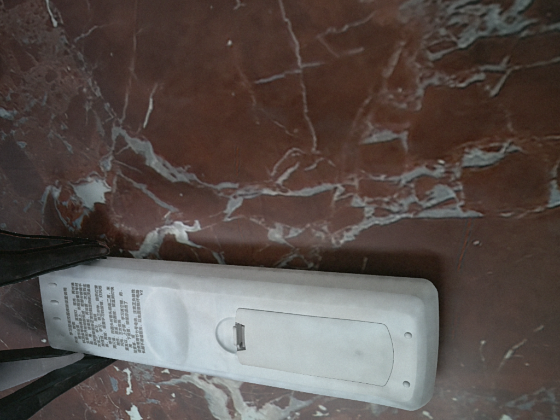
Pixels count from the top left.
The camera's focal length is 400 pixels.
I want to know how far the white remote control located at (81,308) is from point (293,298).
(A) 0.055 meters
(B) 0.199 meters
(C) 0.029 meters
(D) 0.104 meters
(D) 0.104 meters
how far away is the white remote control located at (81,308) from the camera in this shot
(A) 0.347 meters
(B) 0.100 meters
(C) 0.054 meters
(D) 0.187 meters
(D) 0.187 meters
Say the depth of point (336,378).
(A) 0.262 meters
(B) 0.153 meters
(B) 0.153 meters
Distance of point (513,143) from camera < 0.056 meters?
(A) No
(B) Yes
(A) No
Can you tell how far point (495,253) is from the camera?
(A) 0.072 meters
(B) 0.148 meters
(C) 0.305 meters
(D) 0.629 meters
(B) 0.148 meters
